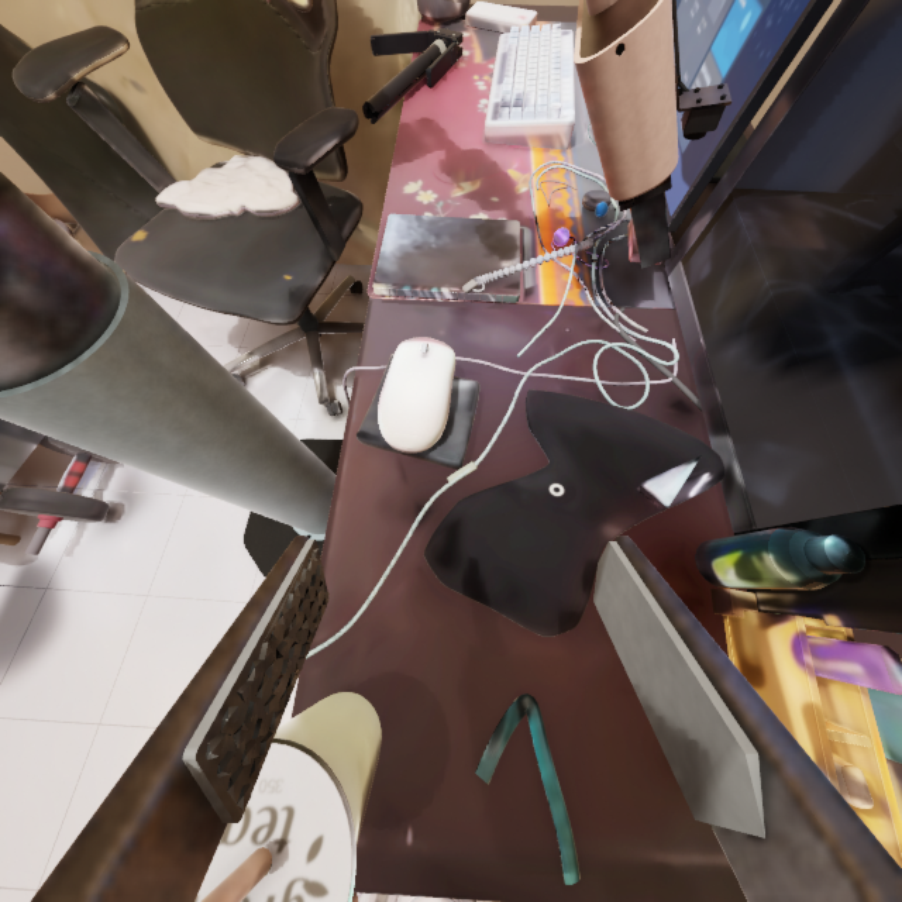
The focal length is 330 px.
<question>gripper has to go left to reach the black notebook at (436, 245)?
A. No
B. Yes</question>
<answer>B. Yes</answer>
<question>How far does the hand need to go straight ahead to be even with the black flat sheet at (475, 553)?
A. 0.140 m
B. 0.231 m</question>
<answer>A. 0.140 m</answer>
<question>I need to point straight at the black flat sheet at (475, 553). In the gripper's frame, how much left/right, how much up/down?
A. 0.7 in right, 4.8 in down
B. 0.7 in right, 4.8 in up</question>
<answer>A. 0.7 in right, 4.8 in down</answer>
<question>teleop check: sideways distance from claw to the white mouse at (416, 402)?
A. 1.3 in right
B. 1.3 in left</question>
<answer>B. 1.3 in left</answer>
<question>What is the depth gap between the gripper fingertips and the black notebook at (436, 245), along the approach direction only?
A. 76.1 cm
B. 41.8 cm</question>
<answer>B. 41.8 cm</answer>
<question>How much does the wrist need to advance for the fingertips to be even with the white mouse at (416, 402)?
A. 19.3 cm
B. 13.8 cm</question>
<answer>A. 19.3 cm</answer>
